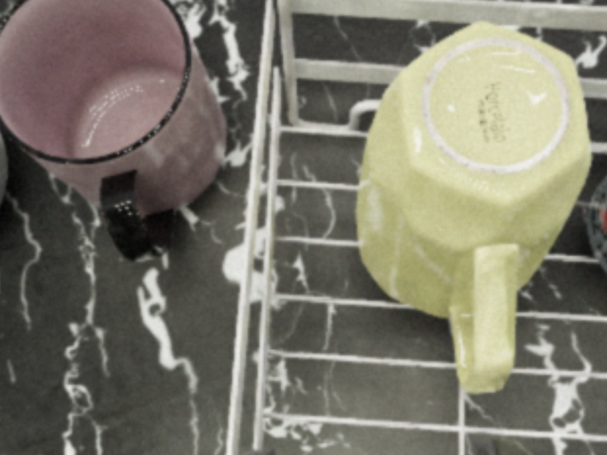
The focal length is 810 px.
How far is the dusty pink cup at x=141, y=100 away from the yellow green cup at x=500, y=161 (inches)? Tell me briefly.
Estimated: 9.6 inches.
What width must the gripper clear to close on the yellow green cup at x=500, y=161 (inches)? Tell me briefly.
2.8 inches wide.
